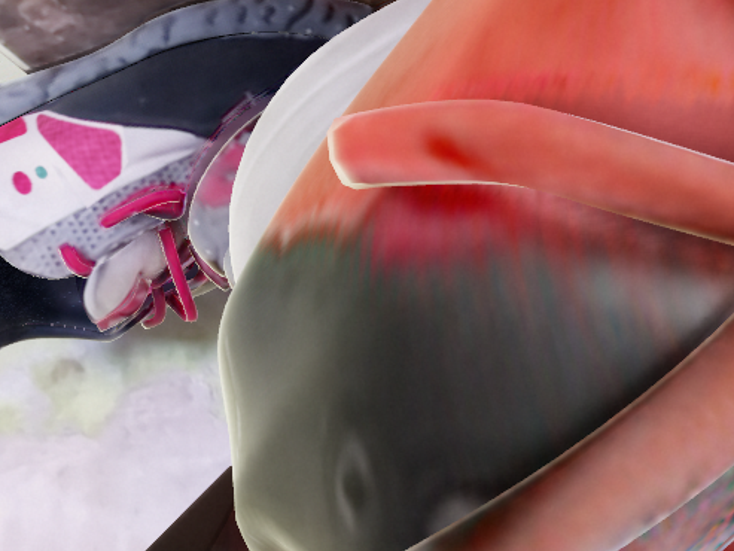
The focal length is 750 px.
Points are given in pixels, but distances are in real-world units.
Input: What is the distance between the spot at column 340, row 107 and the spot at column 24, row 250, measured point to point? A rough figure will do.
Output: 9 inches
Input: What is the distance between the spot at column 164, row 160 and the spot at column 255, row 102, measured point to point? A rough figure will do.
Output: 2 inches
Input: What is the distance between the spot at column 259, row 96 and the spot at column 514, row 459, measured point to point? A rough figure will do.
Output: 12 inches
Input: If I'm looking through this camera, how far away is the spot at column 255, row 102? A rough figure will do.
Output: 12 inches
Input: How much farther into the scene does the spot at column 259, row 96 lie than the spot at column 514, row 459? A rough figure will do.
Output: 11 inches
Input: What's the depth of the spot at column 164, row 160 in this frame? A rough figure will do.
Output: 12 inches
